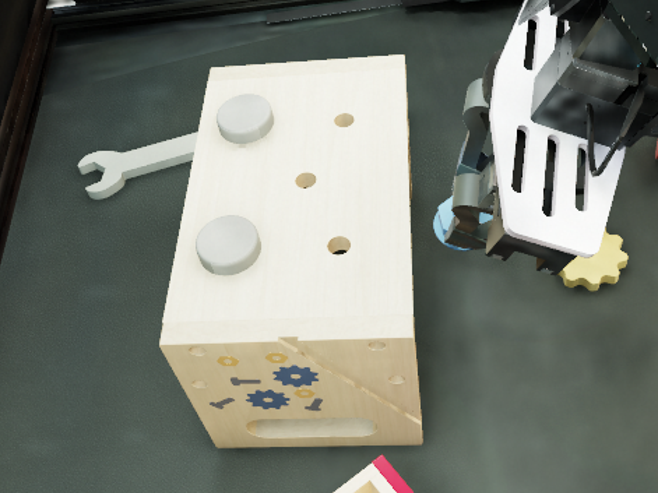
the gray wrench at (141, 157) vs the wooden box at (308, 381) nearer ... wooden box
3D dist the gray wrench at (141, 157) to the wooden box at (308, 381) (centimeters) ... 30.1
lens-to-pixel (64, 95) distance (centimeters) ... 74.1
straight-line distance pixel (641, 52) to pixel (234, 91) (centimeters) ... 33.0
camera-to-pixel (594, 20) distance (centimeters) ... 33.0
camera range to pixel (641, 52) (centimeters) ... 23.2
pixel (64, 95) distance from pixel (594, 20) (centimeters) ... 53.5
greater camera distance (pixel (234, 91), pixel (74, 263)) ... pixel (74, 263)
